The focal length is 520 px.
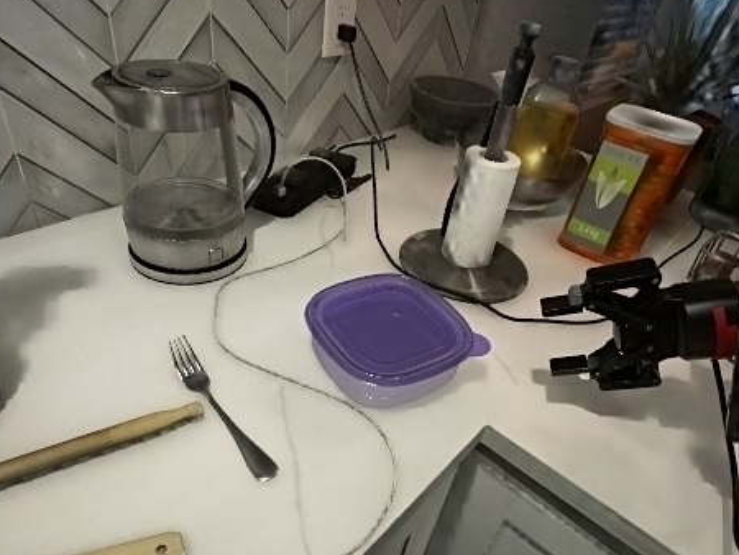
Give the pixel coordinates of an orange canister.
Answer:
(616, 215)

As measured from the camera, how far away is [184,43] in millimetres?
782

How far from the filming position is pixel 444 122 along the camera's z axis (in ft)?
3.752

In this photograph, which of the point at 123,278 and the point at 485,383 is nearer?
the point at 485,383

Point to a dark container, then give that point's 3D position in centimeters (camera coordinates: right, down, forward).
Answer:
[734,194], at (67.8, -15.1, 96.3)

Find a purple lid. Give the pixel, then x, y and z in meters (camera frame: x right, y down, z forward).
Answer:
(365, 339), at (-0.004, 0.068, 0.553)

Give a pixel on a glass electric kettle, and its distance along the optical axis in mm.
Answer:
(194, 146), 590 mm

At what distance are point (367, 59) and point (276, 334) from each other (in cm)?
69.8

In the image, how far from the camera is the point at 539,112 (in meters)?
0.894

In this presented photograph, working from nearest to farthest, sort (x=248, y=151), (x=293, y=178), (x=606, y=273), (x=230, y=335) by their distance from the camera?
(x=606, y=273) → (x=230, y=335) → (x=293, y=178) → (x=248, y=151)

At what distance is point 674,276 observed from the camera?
0.853 meters

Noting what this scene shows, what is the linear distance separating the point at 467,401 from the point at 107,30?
0.651 meters

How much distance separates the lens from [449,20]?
4.040 ft

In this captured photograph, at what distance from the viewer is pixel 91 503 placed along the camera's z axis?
418 mm

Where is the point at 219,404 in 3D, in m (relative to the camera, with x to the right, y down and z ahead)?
(-0.152, 0.131, 0.519)

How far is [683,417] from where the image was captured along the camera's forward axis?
22.97 inches

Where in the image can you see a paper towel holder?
(470,240)

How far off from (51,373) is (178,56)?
49.2 centimetres

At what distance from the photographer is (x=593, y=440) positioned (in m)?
0.538

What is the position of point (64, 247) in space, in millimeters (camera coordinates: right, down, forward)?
(-410, -39, 708)

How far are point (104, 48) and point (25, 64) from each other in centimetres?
9.8

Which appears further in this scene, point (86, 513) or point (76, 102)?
point (76, 102)
